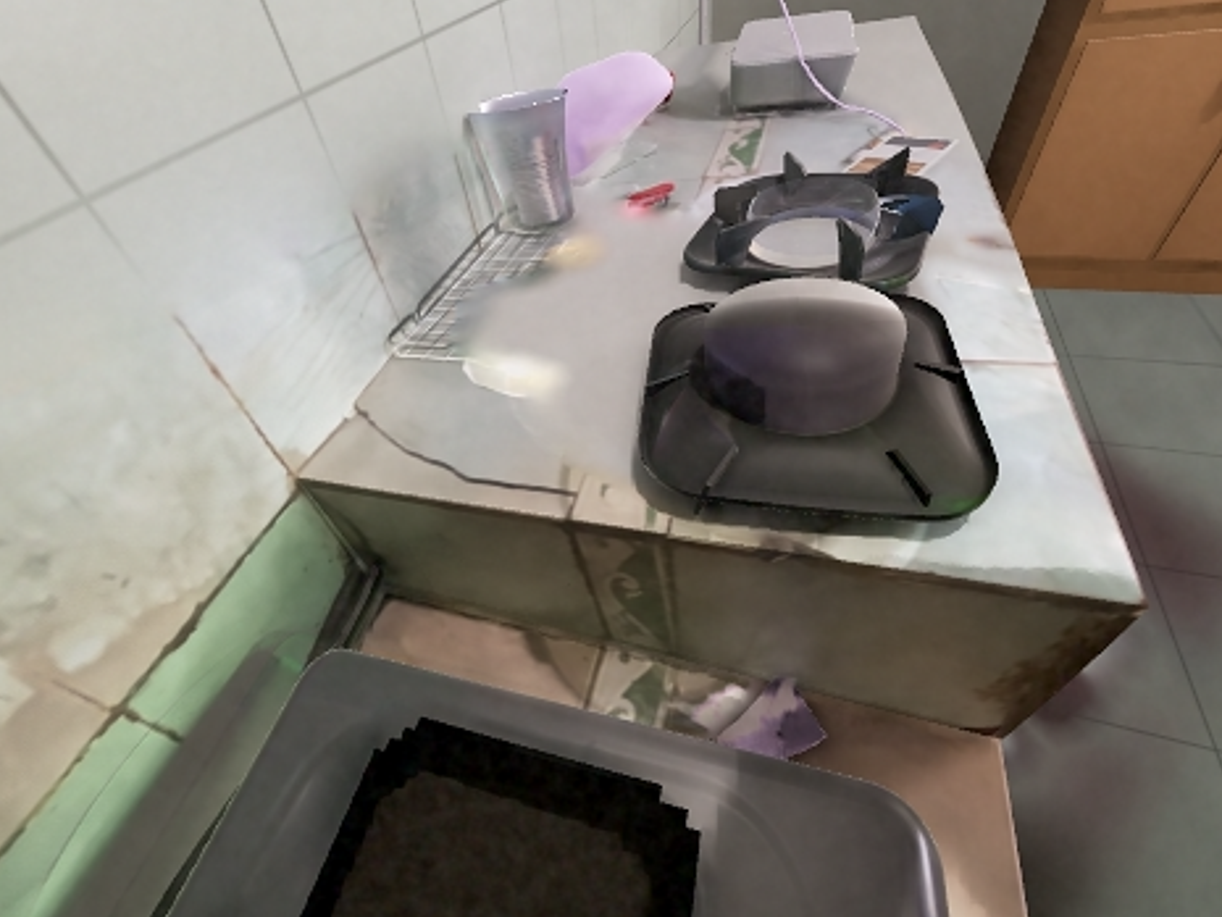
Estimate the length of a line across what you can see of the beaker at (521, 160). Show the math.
Real size ≈ 10.2 cm
Endpoints: (486, 163), (567, 158)
Apparent size = sqrt((567 - 486)^2 + (163 - 158)^2) = 81 px
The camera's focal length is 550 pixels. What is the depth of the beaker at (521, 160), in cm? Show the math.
Depth = focal length * real size / apparent size = 550 * 10.2 / 81 = 69.3 cm
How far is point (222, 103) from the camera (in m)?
0.383
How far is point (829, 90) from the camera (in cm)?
85.0
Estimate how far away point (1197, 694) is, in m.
1.047
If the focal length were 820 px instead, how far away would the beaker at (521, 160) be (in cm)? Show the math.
Depth = focal length * real size / apparent size = 820 * 10.2 / 81 = 103.3 cm
